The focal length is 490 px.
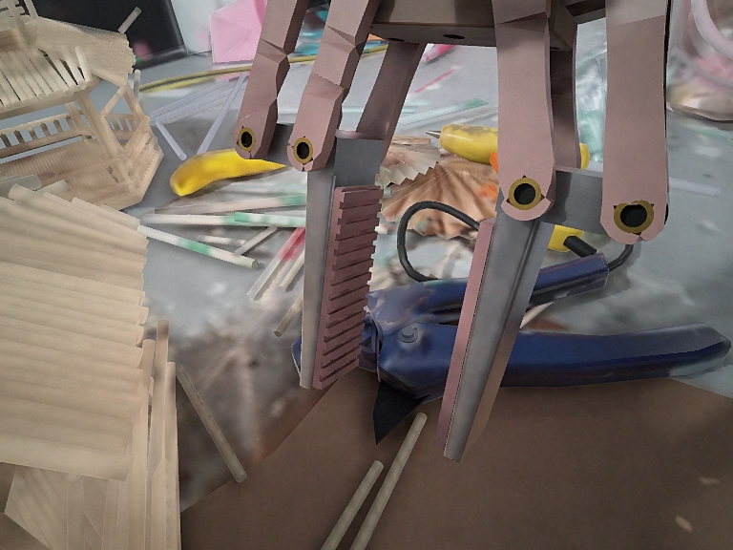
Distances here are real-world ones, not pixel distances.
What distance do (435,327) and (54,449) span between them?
17.6 cm

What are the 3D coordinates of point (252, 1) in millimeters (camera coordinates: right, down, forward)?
(-159, -381, 679)

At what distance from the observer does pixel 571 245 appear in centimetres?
29.2

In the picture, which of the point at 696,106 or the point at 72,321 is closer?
the point at 72,321

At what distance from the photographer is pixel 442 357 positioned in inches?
8.89

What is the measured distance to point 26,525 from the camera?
18.3cm

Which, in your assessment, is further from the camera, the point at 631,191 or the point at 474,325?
the point at 474,325

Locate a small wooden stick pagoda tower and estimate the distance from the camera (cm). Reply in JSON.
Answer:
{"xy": [68, 62], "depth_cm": 34.1}

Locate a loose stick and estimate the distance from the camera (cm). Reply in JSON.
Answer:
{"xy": [364, 540], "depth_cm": 17.6}

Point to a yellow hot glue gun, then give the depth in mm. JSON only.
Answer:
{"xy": [469, 147], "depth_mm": 359}

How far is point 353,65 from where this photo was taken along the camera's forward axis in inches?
4.21

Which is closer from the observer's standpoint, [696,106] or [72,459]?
[72,459]

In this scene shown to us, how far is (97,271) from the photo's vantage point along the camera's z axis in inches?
5.95

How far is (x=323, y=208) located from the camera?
0.122 meters

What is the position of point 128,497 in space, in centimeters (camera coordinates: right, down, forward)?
(-8.5, 7.9, 17.4)

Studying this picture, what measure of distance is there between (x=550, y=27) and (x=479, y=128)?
28.5 centimetres

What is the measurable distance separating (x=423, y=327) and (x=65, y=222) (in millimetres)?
158

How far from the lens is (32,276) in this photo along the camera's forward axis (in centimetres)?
13.8

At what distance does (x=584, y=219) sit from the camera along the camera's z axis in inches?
3.54

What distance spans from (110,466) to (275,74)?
0.091 m
